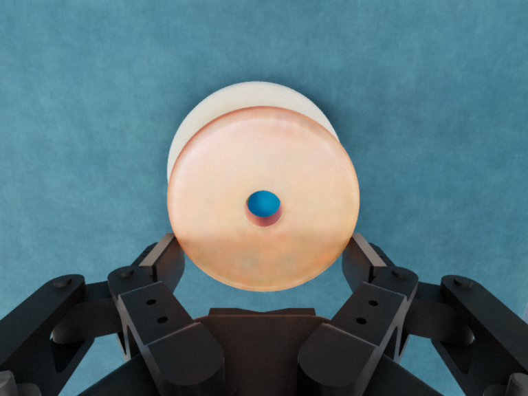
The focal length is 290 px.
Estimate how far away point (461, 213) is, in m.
0.213
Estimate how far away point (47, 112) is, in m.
0.194
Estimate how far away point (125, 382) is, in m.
0.061
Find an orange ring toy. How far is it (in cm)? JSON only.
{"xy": [226, 174], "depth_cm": 12.6}
